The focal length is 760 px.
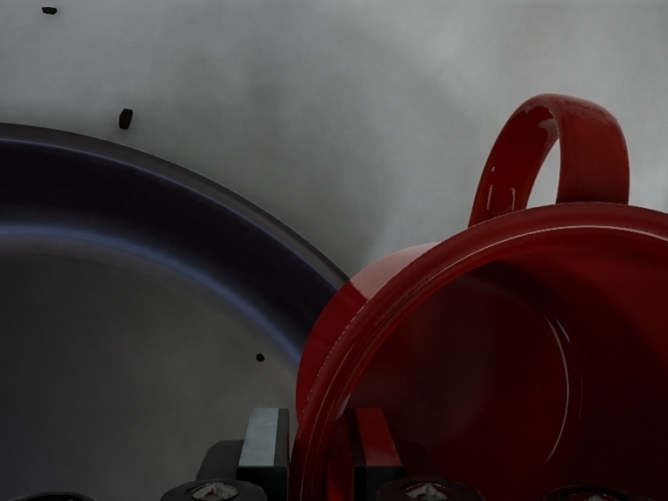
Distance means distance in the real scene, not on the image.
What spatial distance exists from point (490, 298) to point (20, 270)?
6.45 inches

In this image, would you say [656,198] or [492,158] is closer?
[492,158]

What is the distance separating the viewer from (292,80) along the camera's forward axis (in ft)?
0.89

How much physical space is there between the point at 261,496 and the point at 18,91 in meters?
0.22

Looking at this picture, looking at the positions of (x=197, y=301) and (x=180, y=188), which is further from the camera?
(x=197, y=301)

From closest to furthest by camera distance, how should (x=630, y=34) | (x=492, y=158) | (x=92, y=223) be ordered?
(x=492, y=158), (x=92, y=223), (x=630, y=34)

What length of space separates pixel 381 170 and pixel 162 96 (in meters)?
0.08

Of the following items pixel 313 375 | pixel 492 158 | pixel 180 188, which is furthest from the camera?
pixel 180 188

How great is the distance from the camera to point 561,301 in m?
0.19

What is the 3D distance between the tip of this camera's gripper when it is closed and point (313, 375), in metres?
0.02

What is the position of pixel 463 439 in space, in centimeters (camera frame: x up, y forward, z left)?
(-4.8, 19.2, -3.2)

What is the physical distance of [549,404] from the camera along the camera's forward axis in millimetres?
195

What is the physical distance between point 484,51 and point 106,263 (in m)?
0.15

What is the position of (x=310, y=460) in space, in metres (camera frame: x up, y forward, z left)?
(-0.030, 0.110, 0.003)

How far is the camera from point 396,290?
11.1 cm

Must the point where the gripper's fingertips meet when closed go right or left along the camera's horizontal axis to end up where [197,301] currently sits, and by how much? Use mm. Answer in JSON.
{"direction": "left", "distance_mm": 45}

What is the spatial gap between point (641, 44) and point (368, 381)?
175mm

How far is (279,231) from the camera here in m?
0.22

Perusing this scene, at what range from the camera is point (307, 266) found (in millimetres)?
218

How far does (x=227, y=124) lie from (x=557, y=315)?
13.6 centimetres

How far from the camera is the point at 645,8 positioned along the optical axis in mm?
280

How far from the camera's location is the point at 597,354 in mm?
188

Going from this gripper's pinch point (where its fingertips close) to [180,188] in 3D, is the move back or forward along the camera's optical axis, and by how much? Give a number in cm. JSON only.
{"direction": "forward", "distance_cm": 8.1}

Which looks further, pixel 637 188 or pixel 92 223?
pixel 637 188

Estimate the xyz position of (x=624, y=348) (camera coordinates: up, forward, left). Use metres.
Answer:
(-0.022, 0.173, -0.065)

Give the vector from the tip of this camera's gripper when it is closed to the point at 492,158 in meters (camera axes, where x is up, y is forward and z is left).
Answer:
(0.059, 0.043, -0.040)

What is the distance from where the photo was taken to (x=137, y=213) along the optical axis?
251 millimetres
